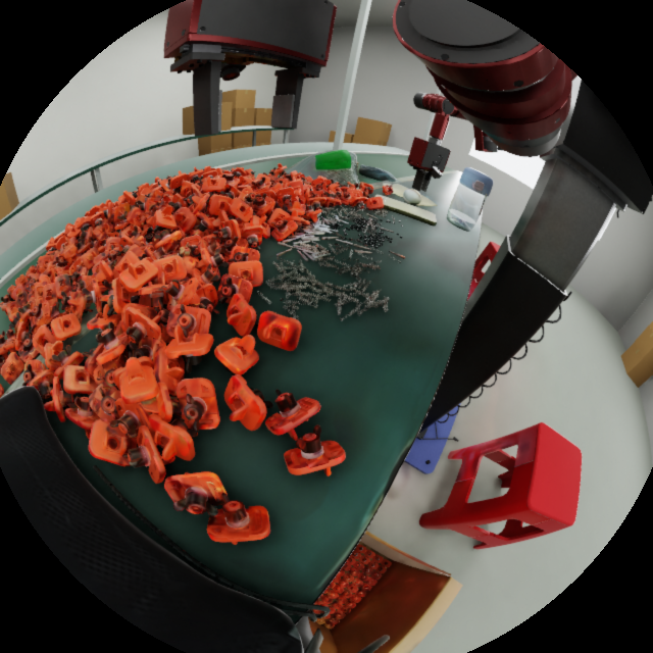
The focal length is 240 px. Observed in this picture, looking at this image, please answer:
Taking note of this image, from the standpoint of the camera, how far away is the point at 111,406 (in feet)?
0.38

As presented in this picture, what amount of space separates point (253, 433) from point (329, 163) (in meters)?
0.60

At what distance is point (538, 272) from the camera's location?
1.131ft

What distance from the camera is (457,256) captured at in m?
0.38

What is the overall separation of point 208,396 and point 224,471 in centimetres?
5.1

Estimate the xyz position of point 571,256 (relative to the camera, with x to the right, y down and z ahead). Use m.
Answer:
(0.463, -0.132, 0.281)

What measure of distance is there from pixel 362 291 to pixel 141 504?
0.28 meters

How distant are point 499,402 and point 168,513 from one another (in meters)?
1.42

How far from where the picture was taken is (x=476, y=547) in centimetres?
53.7

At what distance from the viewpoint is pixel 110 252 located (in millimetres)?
205

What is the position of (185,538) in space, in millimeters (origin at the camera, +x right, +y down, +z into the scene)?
(-87, 131, 93)

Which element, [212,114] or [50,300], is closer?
[212,114]

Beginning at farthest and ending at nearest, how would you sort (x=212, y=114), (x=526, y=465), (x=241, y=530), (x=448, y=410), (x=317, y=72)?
(x=448, y=410) > (x=526, y=465) > (x=317, y=72) > (x=212, y=114) > (x=241, y=530)

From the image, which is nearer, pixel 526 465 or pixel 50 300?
pixel 50 300

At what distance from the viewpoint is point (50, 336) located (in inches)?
5.36

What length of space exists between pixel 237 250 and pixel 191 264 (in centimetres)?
5.7

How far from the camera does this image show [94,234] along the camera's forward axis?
0.25 metres

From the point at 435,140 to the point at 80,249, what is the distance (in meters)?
0.84

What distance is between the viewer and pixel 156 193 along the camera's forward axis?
0.29 metres

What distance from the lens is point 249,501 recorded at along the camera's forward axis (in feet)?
0.39

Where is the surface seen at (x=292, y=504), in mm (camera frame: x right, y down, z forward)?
(-21, 111, 123)

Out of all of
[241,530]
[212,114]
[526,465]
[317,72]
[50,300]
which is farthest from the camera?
[526,465]

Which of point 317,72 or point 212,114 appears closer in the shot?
point 212,114
